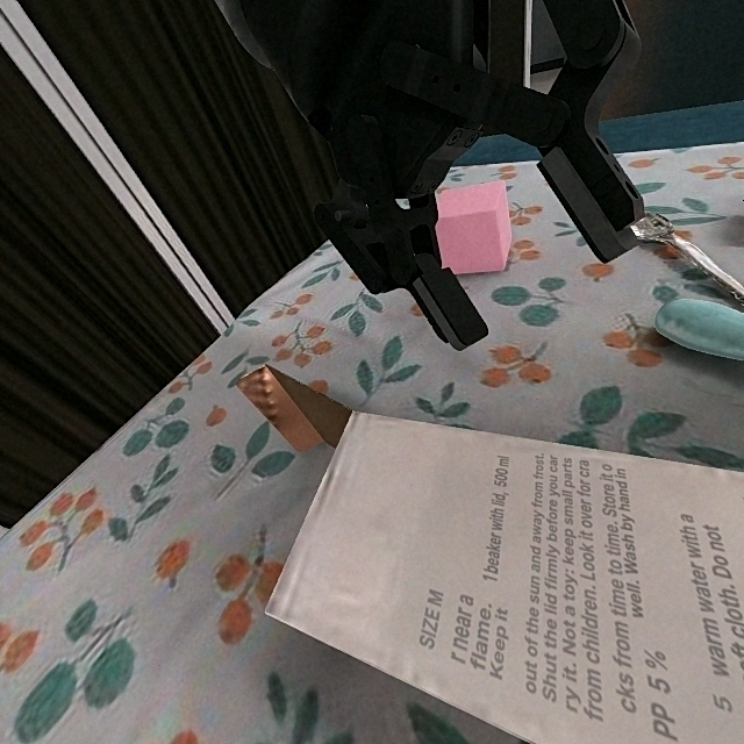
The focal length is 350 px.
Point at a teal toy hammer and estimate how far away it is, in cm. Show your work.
Location: (674, 321)
Endpoints: (696, 349), (708, 301)
Size in the image = sqrt((708 - 696)^2 + (349 - 301)^2) = 49 px
Physical size ≈ 3.2 cm
Depth = focal length * physical size / size in the image = 350 * 3.2 / 49 = 22.9 cm
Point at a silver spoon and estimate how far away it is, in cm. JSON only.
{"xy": [659, 228], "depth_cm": 34.1}
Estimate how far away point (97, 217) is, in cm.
59.1
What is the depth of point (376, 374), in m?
0.316
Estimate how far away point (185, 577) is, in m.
0.234
